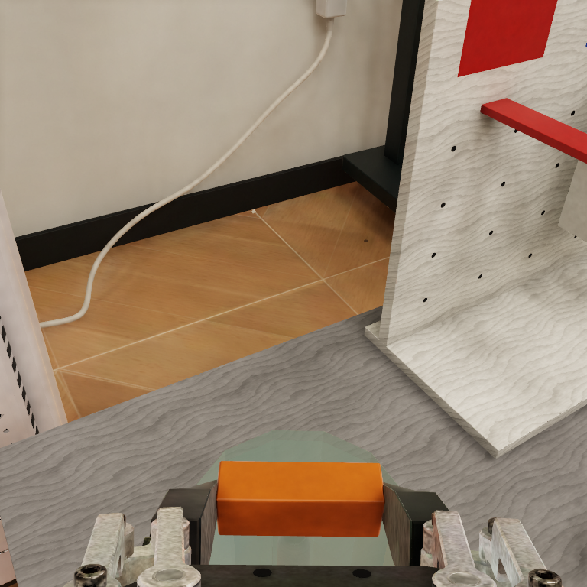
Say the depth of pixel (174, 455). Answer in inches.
Around 16.2 inches.
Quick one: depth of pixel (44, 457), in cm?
I'd estimate 40.9 centimetres.
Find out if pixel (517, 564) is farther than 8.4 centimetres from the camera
Yes
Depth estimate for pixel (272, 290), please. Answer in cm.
Around 97.9 centimetres.
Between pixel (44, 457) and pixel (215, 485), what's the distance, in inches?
The distance is about 9.8 inches.
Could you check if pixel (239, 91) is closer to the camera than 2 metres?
Yes
